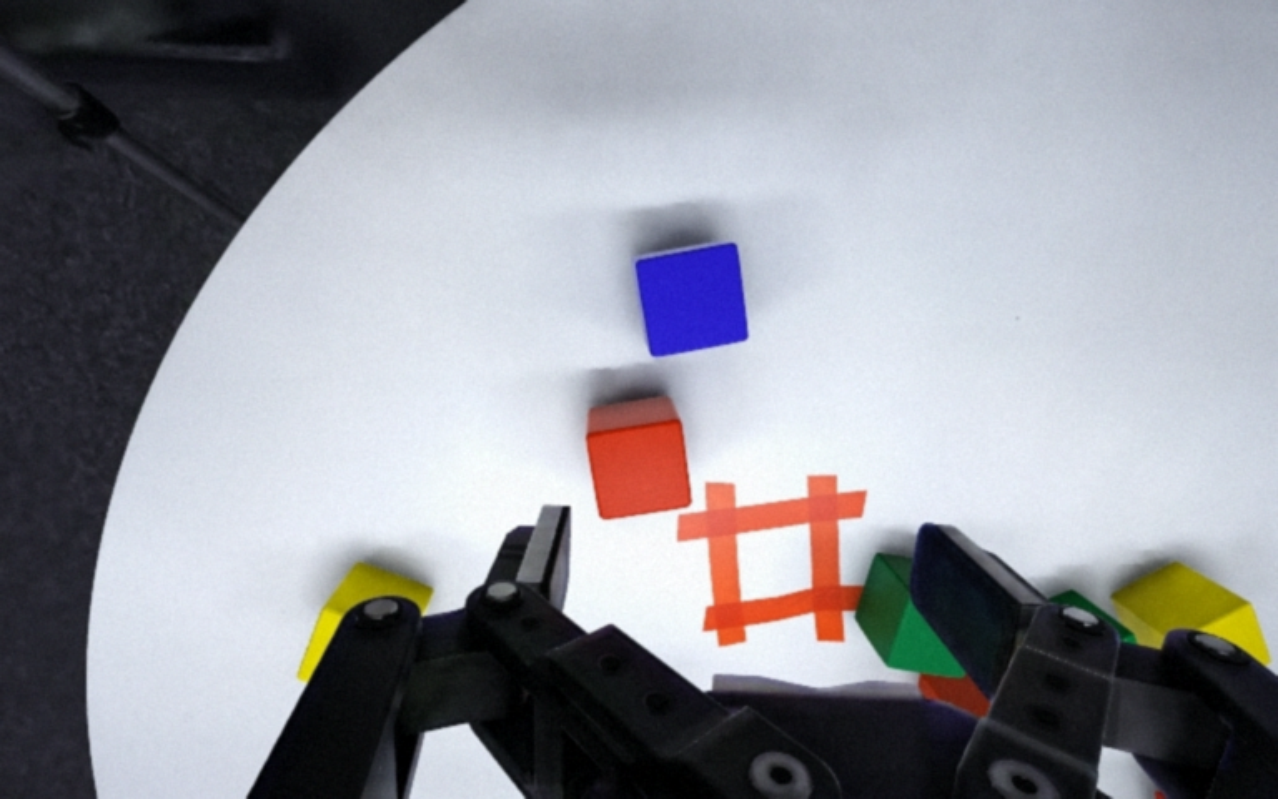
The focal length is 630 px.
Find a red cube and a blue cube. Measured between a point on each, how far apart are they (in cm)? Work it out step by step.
Red cube: pixel (649, 451), depth ≈ 32.4 cm
Blue cube: pixel (699, 303), depth ≈ 30.7 cm
Gap across the image ≈ 7.7 cm
Depth gap = 32.4 - 30.7 = 1.7 cm
Total distance = √(gap across the image² + depth gap²) = √(7.7² + 1.7²) = 7.9 cm
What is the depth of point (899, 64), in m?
0.333
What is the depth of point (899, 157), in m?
0.344
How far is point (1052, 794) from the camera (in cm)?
6.4
